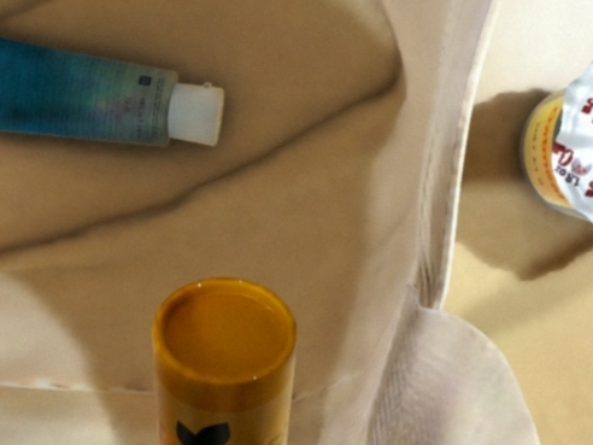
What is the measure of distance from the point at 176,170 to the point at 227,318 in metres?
0.406

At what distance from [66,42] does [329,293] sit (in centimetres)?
24.2

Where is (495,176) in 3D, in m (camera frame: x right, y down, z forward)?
(0.110, -0.026, 0.520)

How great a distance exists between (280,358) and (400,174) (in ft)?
0.934

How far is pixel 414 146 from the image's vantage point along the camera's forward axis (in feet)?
1.233

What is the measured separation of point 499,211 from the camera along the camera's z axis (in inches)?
20.50

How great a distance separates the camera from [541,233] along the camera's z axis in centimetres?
52.3

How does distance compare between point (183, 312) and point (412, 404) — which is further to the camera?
point (412, 404)

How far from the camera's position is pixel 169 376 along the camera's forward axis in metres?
0.096

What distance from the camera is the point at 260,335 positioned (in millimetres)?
100

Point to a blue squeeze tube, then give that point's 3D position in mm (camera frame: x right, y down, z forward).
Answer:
(125,98), at (-89, -65, 469)

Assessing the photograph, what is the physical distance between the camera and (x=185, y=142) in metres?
0.501

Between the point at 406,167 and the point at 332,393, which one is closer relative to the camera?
the point at 332,393

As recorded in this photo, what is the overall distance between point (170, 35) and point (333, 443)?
306 mm

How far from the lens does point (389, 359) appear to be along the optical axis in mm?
189

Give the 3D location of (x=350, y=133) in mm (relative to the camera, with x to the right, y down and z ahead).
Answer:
(28, -47, 486)

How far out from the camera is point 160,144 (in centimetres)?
47.9
